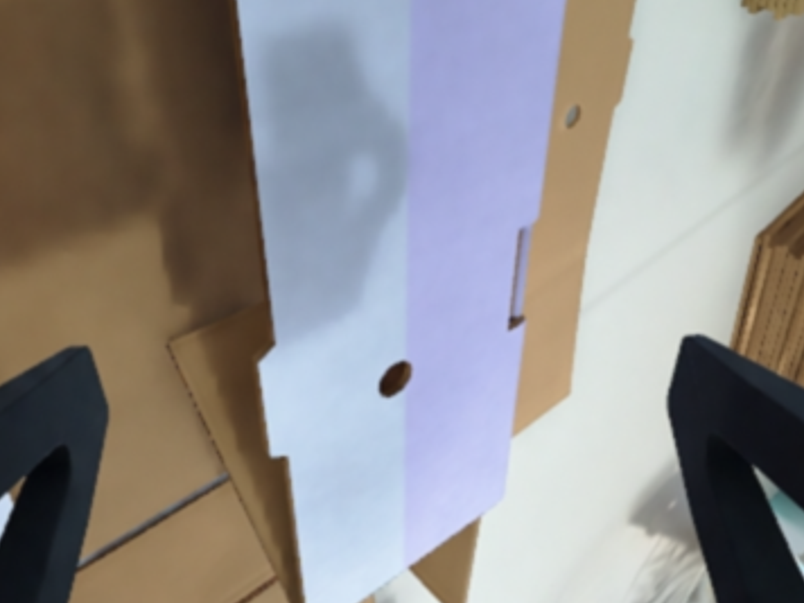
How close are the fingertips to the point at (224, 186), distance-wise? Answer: 15.0 cm
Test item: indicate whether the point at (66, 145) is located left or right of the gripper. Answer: left
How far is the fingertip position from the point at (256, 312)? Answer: 16.3 cm
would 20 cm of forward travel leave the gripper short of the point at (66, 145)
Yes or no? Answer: no
